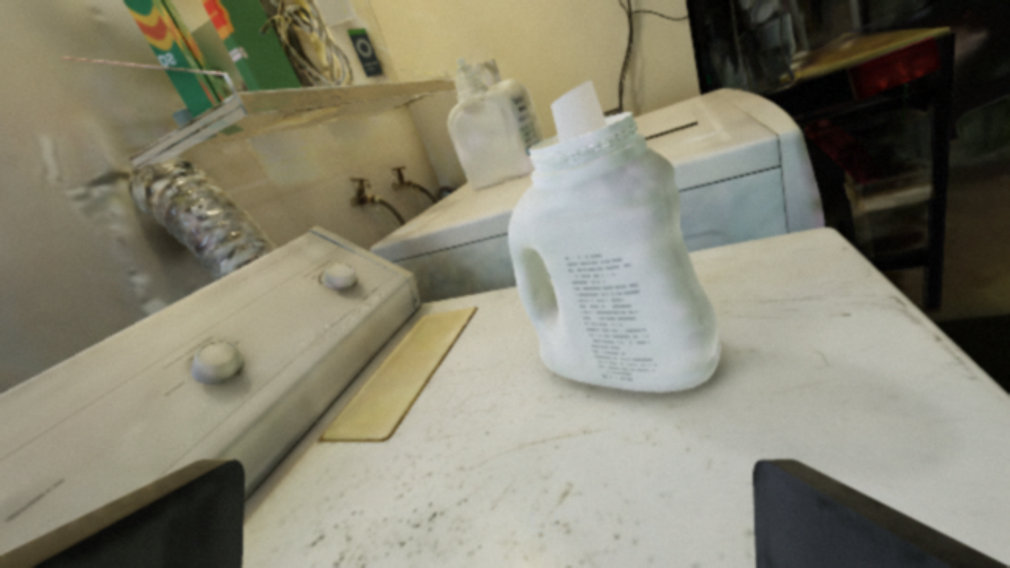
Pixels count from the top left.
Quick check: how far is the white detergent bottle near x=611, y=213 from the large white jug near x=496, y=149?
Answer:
26.4 inches
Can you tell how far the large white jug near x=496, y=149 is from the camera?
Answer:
33.6 inches
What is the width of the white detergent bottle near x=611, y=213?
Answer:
5.1 inches
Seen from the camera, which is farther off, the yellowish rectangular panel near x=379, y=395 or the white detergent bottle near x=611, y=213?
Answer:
the yellowish rectangular panel
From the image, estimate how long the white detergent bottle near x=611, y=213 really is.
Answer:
8.1 inches
